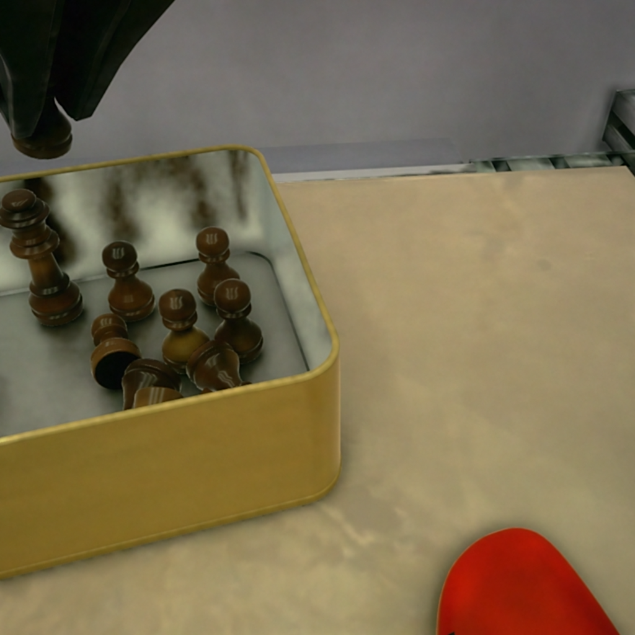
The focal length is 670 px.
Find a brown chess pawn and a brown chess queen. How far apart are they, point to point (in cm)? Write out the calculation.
Brown chess pawn: pixel (136, 302), depth: about 23.2 cm
Brown chess queen: pixel (61, 306), depth: about 23.1 cm
Offset across the image: about 2.5 cm
Depth offset = 23.2 - 23.1 = 0.1 cm
Total distance = sqrt(offset across the image^2 + depth offset^2) = sqrt(2.5^2 + 0.1^2) = 2.5 cm
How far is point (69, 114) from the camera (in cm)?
18.2
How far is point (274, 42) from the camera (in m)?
0.337
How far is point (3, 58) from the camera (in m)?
0.142
